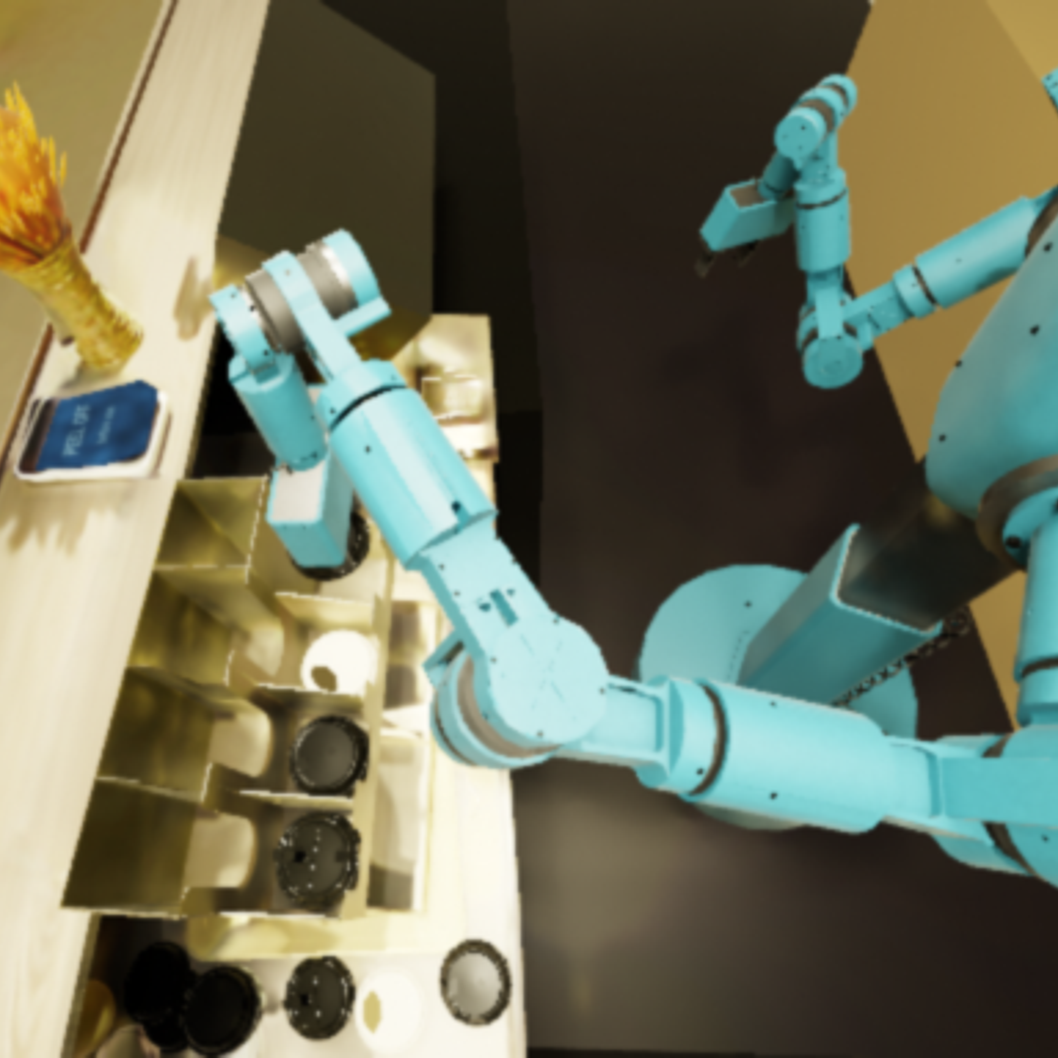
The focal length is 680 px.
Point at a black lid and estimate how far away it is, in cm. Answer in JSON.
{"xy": [210, 1020], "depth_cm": 80.5}
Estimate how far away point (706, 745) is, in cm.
42.7
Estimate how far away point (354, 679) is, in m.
0.776
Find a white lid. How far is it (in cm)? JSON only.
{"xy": [387, 996], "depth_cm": 83.1}
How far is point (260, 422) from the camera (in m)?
0.510
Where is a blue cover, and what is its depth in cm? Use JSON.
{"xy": [114, 431], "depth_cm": 88.4}
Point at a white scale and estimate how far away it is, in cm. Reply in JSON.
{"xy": [133, 469], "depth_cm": 86.0}
